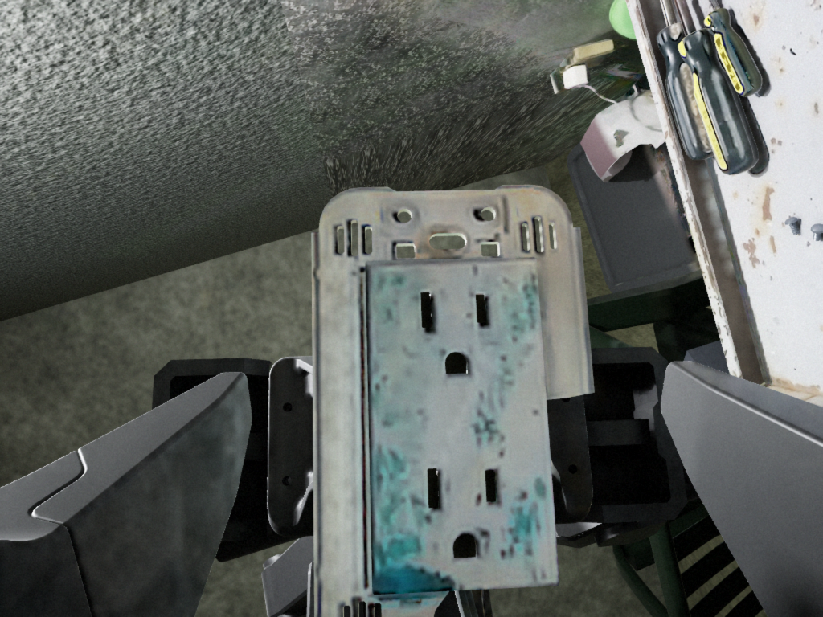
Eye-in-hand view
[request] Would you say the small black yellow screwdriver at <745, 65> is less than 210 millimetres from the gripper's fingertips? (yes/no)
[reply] no
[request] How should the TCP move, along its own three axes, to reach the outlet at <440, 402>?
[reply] The fingertips need to go 1 millimetre to the left, 14 millimetres down and 21 millimetres forward.
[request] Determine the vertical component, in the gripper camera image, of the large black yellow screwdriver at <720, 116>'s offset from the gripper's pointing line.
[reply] Shift 26 millimetres up to line up.
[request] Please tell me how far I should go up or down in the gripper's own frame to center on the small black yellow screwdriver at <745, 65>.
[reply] In the gripper's frame, the vertical correction needed to align with the small black yellow screwdriver at <745, 65> is 55 millimetres up.
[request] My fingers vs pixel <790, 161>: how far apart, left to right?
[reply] Probably 217 millimetres to the right.
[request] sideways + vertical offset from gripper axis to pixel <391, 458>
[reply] You'd go 12 millimetres to the left and 24 millimetres down.
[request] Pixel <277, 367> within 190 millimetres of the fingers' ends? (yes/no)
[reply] yes
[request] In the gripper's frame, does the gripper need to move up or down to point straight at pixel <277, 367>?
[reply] In the tool frame, the vertical direction toward pixel <277, 367> is down.
